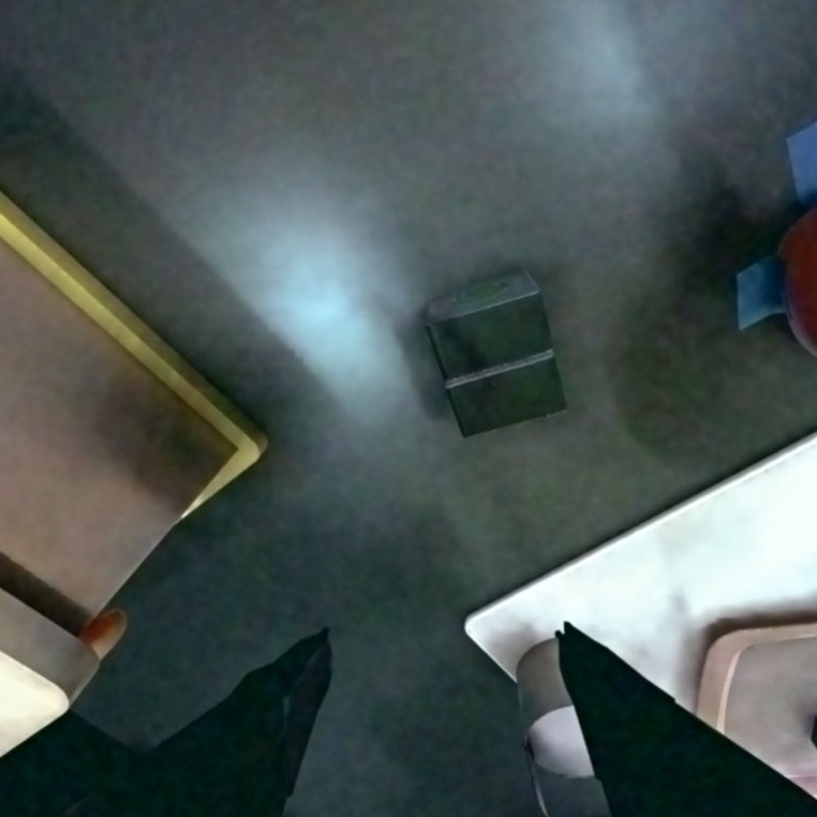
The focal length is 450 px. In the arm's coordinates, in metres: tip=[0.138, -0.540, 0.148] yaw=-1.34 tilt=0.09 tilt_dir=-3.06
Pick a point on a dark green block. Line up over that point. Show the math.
Dark green block: at (500, 330)
Where the gripper would land: (448, 465)
Error right in the picture ≈ 0.017 m
Error up in the picture ≈ 0.073 m
Picture right, in the arm's axes = (cos(yaw), sin(yaw)) = (cos(-1.34), sin(-1.34)) = (0.229, -0.973)
Picture up, in the arm's axes = (-sin(yaw), cos(yaw)) = (0.973, 0.229)
Move = error right × picture right + error up × picture up = 0.017 × (0.229, -0.973) + 0.073 × (0.973, 0.229) = (0.075, 0.000) m
Target = tip + move = (0.138, -0.540) + (0.075, 0.000) = (0.213, -0.540) m
Length of the move = √(0.075² + 0.000²) = 0.075 m
Lined up to begin with (within 0.02 m)? 0.075 ≥ 0.02, so no
